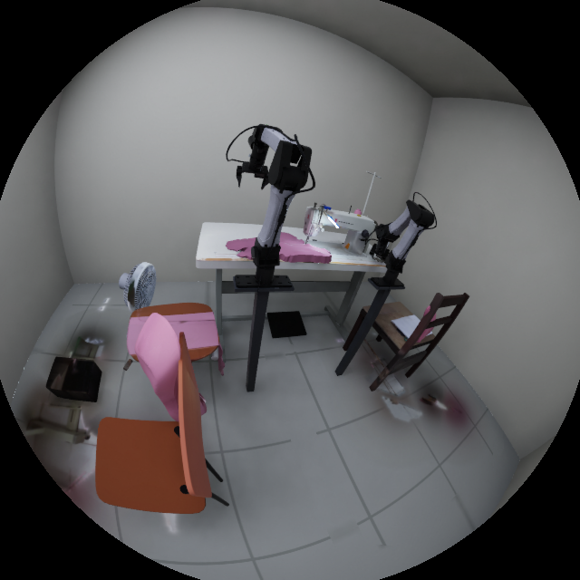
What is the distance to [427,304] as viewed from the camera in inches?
77.50

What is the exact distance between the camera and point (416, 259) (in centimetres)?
210.0

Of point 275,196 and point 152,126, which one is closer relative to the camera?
point 275,196

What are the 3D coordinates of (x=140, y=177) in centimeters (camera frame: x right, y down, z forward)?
(-121.3, -91.2, 121.0)

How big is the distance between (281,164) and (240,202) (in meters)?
1.323

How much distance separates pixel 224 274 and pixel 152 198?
99.9 centimetres

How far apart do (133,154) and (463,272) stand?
3093 mm

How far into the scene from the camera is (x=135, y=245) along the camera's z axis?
4.951ft

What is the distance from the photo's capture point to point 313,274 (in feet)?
7.653

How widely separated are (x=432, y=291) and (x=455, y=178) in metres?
1.258

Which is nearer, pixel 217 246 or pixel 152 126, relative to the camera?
pixel 217 246

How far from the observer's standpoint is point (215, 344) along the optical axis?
32.05 inches

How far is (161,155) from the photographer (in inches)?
46.63

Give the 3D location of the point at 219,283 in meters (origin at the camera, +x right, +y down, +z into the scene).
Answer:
(-0.404, -0.039, 1.157)

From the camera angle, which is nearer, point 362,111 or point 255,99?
point 255,99

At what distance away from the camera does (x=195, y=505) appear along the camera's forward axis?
313 millimetres

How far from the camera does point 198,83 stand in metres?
0.921
